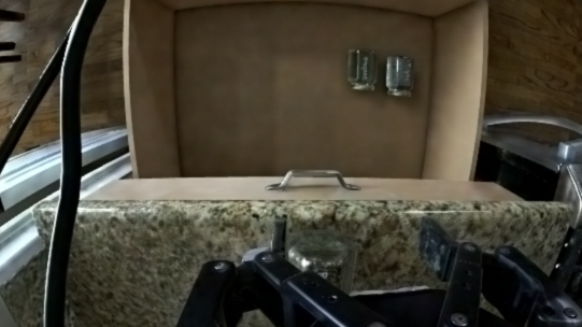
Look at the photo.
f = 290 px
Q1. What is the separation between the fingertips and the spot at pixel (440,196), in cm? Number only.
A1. 25.8

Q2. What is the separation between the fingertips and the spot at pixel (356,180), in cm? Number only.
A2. 26.9

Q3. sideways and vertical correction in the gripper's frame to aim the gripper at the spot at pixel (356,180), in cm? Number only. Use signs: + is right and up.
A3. (5.6, -4.8)

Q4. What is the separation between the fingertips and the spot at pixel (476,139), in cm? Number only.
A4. 44.5

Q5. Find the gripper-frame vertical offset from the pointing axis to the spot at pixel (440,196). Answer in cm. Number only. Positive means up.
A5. -5.1

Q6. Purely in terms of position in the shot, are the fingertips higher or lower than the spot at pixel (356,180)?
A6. lower

